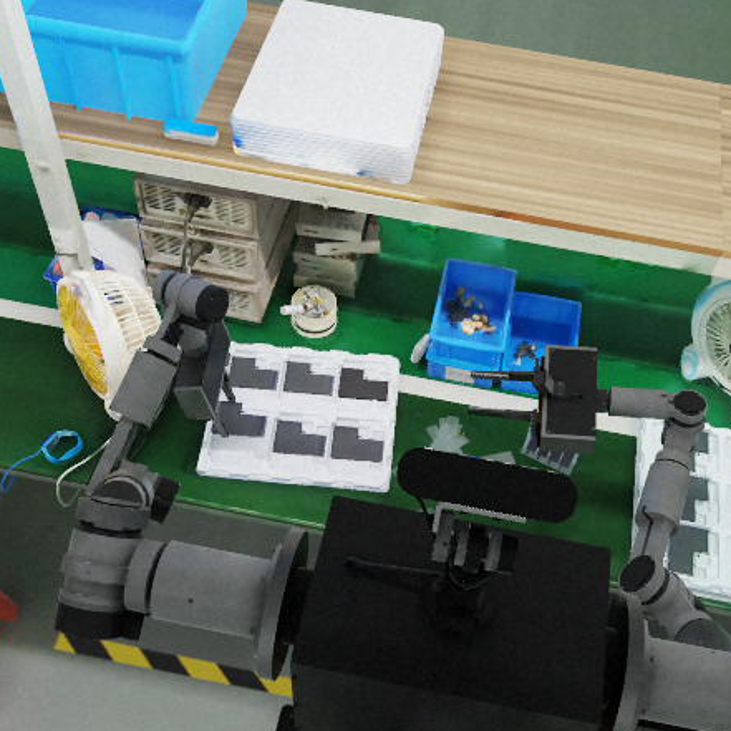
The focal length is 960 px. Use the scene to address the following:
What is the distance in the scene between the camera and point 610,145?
1508 millimetres

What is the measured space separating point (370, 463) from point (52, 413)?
0.557 m

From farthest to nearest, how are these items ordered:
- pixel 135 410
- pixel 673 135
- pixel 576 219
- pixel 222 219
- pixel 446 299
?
pixel 446 299 > pixel 222 219 > pixel 673 135 > pixel 576 219 > pixel 135 410

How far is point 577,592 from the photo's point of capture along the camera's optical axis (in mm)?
921

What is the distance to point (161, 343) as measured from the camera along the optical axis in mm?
1330

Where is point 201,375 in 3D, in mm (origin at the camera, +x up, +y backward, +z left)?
(-15, -1447, 245)

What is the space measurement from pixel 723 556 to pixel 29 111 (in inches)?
49.42

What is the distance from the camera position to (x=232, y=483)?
161.0cm

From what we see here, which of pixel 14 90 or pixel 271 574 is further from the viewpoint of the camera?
pixel 14 90

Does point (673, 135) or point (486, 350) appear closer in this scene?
point (673, 135)

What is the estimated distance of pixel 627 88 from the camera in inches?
62.88

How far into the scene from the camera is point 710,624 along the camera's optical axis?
1140 millimetres

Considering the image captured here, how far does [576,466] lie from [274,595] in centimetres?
86.0

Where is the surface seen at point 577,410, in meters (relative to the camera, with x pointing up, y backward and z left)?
(-0.065, -1.369, -0.306)

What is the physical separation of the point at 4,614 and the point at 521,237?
1.471 meters

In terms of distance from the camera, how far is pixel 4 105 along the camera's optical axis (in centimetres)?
149.9

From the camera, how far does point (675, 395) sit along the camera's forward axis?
1.384 metres
